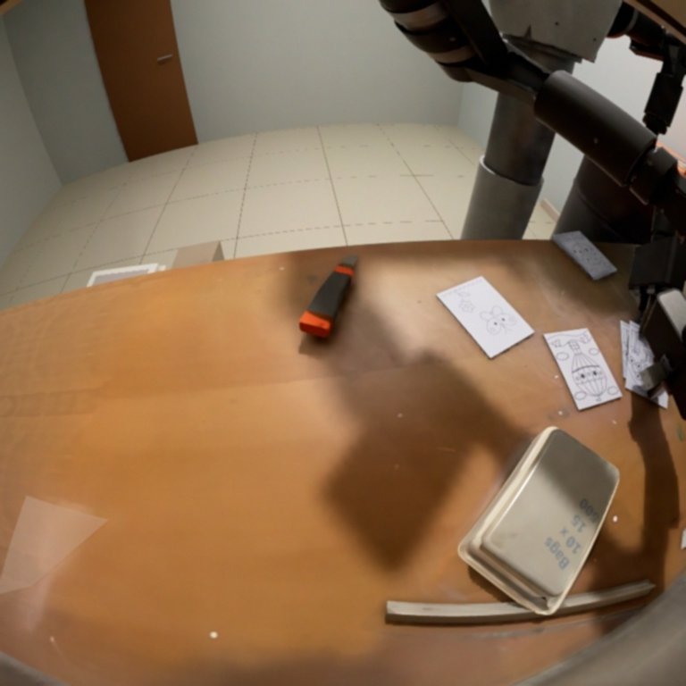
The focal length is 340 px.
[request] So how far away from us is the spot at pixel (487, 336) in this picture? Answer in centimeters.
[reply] Close to 42.7 cm.
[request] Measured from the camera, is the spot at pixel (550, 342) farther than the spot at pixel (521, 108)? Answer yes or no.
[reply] No
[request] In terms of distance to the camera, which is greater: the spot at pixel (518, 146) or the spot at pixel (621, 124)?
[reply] The spot at pixel (518, 146) is deeper.
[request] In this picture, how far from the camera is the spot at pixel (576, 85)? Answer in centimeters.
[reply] 18.3 cm from the camera.
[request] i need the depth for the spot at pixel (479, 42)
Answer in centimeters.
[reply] About 20.3 cm from the camera.
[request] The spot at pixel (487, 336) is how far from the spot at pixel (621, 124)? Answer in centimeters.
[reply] roughly 30.7 cm
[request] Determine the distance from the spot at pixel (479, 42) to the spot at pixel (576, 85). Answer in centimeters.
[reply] roughly 9.2 cm
